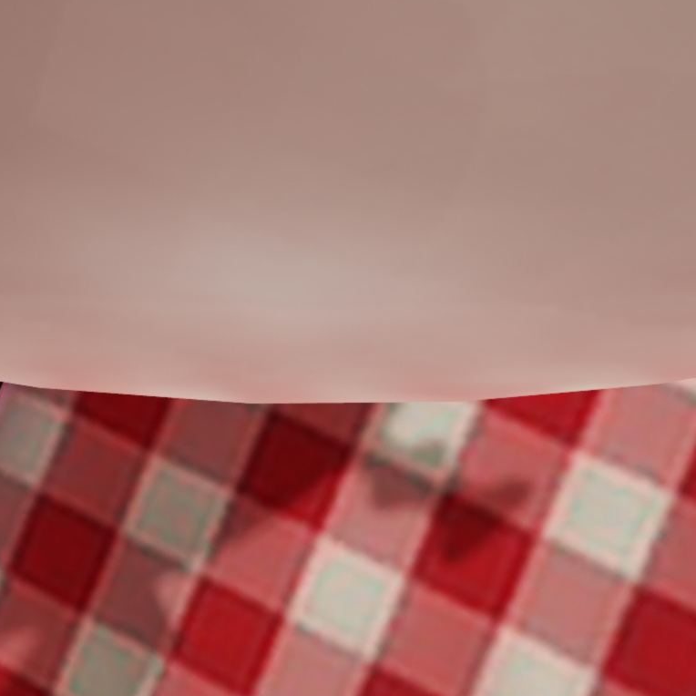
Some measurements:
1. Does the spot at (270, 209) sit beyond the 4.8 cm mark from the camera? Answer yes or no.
no
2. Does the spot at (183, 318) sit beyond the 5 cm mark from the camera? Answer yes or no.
no
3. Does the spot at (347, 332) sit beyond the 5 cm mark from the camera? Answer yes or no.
no
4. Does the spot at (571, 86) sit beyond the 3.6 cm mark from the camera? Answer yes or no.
no
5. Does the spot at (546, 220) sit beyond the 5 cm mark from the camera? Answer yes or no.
no
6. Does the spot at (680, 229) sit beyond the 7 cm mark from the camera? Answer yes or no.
no
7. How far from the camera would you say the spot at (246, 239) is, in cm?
~2.7 cm
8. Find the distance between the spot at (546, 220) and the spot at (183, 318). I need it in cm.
~1.2 cm
